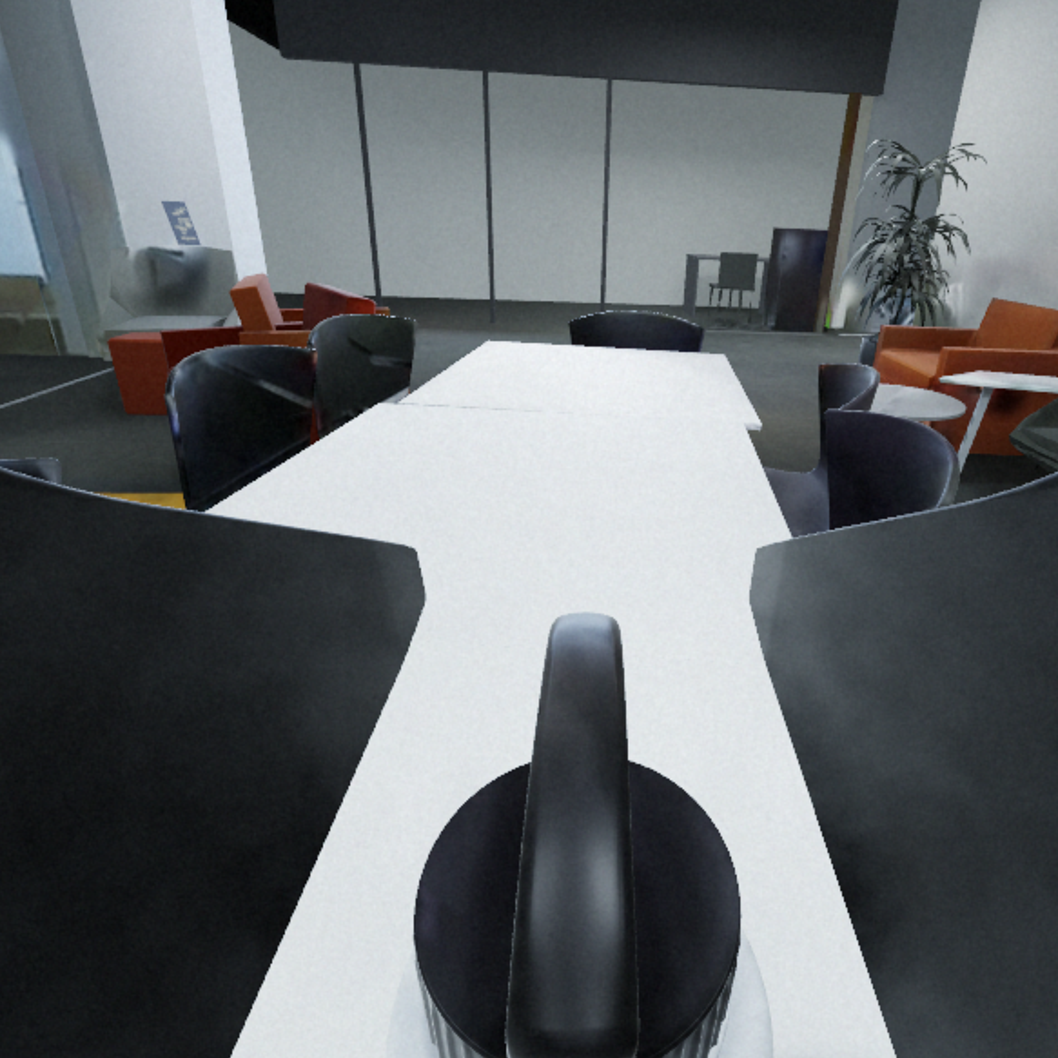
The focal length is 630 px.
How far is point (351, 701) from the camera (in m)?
0.080
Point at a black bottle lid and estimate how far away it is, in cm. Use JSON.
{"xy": [628, 964], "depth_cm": 8.4}
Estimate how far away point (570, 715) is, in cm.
11.4
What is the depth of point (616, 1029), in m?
0.079
